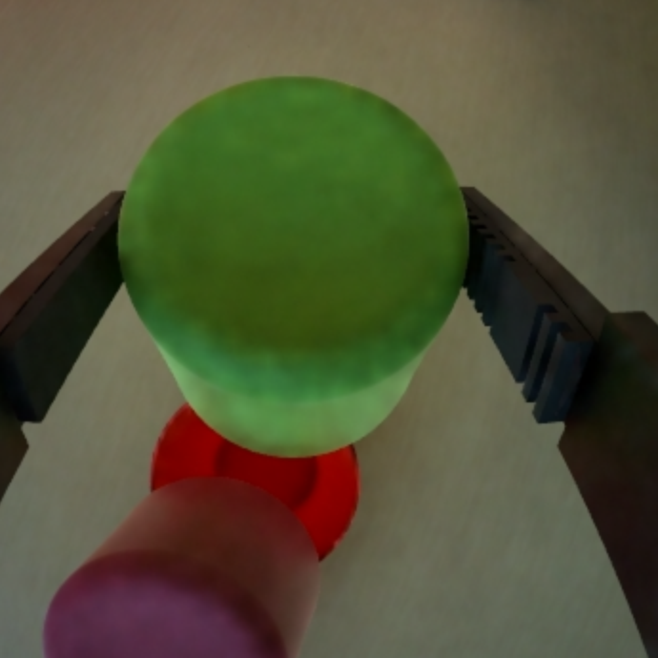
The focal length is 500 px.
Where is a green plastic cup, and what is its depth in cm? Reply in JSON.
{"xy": [281, 287], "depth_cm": 6.9}
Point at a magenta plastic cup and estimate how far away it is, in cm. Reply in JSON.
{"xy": [212, 588], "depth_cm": 8.8}
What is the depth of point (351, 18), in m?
0.33
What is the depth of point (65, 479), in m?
0.25
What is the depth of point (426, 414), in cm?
25.3
